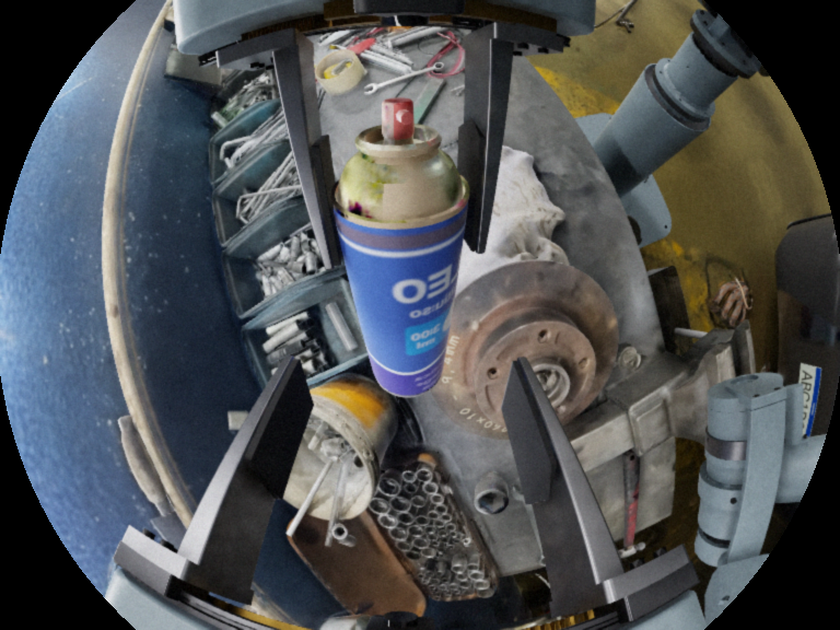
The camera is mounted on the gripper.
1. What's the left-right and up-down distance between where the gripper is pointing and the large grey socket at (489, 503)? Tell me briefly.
Adjust 11.7 centimeters right and 36.6 centimeters down.
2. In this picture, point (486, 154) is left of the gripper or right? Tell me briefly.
That's right.
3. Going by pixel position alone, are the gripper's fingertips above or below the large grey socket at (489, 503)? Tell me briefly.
The gripper's fingertips appear above the large grey socket at (489, 503) in the image.
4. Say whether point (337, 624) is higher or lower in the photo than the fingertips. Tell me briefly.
In the photo, point (337, 624) appears lower than the fingertips.
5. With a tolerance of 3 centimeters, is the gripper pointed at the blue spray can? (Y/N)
N
